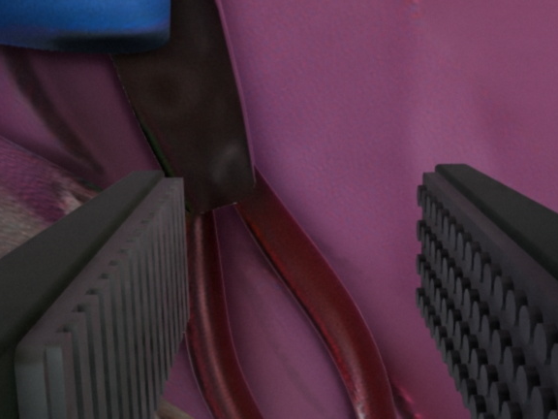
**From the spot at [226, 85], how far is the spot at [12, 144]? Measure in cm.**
approximately 6.1 centimeters

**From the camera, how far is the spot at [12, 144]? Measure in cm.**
approximately 21.3 centimeters

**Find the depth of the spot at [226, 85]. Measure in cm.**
approximately 19.8 centimeters

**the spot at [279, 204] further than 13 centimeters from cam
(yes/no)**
yes

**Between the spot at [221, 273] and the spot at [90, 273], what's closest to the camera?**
the spot at [90, 273]

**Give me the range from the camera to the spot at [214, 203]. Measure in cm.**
approximately 20.8 centimeters

